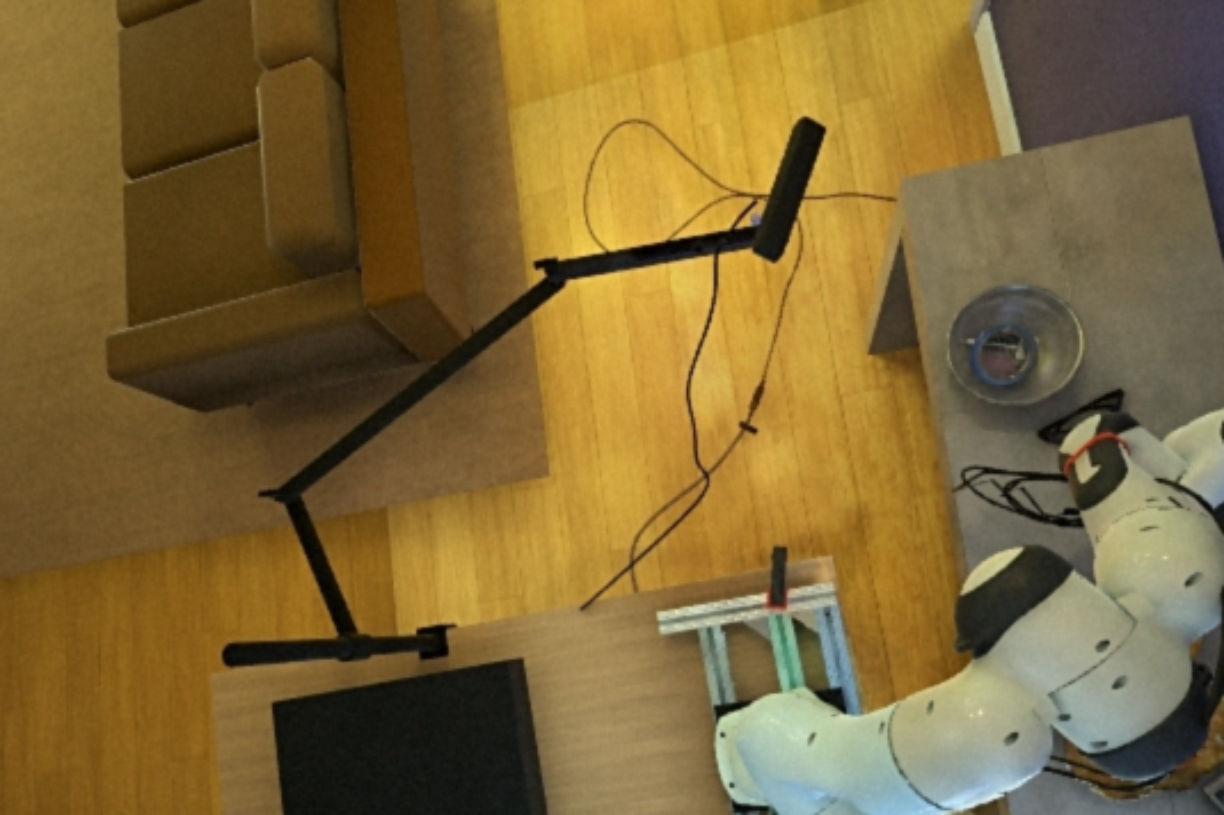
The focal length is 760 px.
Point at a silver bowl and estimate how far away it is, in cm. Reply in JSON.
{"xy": [1046, 305], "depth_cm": 121.0}
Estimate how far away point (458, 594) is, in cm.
226.3
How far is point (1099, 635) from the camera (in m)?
0.625
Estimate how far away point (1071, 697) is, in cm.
63.3
